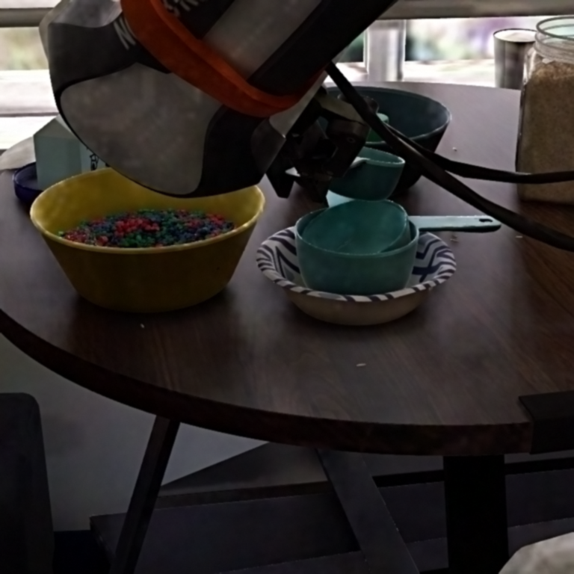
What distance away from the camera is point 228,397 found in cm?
77.2

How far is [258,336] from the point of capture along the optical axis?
0.847 meters

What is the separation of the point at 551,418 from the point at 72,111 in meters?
0.413

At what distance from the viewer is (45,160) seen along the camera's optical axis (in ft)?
3.549

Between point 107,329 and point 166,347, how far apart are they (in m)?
0.053

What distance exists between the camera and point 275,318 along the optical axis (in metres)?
0.872

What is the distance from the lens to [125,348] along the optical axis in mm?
832

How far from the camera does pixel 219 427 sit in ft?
2.544

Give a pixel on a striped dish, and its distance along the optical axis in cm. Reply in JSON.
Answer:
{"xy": [270, 252], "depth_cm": 89.1}

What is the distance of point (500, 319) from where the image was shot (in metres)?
0.870

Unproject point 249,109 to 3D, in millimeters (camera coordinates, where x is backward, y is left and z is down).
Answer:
(-385, 12, -58)

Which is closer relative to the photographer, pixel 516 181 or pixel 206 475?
pixel 516 181

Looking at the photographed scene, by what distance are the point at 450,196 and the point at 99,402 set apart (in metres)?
1.086

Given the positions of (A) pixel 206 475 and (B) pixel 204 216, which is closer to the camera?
(B) pixel 204 216

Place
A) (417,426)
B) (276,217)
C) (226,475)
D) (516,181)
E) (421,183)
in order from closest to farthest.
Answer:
(516,181)
(417,426)
(276,217)
(421,183)
(226,475)

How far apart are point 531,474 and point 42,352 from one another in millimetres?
772

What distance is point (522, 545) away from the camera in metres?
1.296

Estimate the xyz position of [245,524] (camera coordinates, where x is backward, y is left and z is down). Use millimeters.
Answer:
(-1347, 47, 270)
